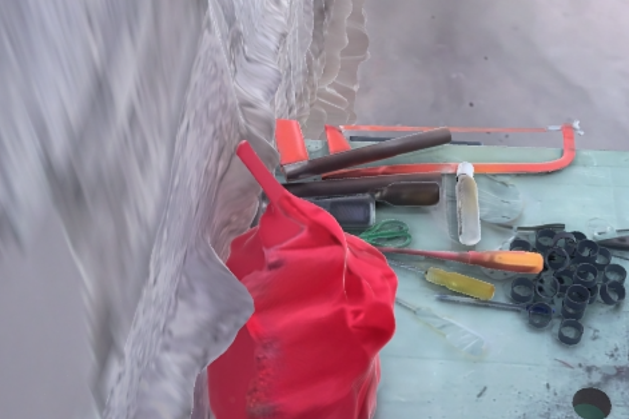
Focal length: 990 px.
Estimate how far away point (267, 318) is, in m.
0.947
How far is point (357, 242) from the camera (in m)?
1.024
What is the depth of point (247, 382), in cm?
97.6
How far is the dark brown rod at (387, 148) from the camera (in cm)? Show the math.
True size ≈ 23.8 cm
Endpoints: (284, 174), (451, 133)
Size in pixels = √((451 − 284)² + (174 − 133)²) = 172 px
Distance = focal length × true size ÷ size in pixels = 990 × 23.8 ÷ 172 = 137.0 cm
